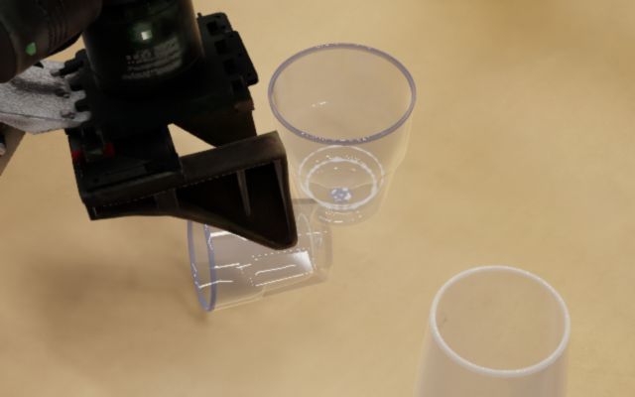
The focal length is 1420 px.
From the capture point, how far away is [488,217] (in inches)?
33.76

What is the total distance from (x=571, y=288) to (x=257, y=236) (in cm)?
19.6

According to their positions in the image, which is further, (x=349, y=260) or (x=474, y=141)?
(x=474, y=141)

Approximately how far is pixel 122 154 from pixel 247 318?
14.6 cm

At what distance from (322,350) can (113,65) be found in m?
0.205

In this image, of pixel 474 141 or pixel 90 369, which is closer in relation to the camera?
pixel 90 369

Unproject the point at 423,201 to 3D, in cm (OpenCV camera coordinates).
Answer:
(6.5, 0.2, 86.7)

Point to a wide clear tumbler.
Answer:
[322,135]

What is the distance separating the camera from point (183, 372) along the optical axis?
0.779 metres

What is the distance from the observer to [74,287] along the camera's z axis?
2.694ft

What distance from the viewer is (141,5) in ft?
2.205

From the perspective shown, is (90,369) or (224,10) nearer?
(90,369)

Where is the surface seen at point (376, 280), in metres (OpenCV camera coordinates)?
(0.034, 0.048, 0.824)

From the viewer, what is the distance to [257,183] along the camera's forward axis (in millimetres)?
726

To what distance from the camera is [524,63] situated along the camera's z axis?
3.135ft

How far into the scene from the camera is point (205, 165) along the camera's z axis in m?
0.695

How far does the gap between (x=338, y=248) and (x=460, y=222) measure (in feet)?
0.252

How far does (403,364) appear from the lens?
2.564ft
